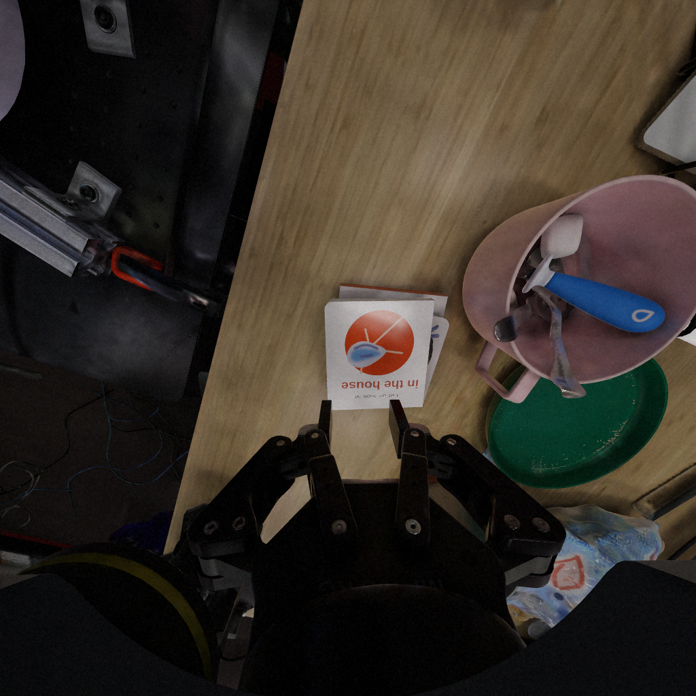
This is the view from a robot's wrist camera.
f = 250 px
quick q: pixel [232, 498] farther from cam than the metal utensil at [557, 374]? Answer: No
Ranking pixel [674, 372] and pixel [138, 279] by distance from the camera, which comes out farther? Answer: Pixel [674, 372]
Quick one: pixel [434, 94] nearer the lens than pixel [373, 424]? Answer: Yes
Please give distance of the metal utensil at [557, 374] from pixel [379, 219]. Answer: About 18.1 cm
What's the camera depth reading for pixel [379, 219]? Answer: About 21.8 cm
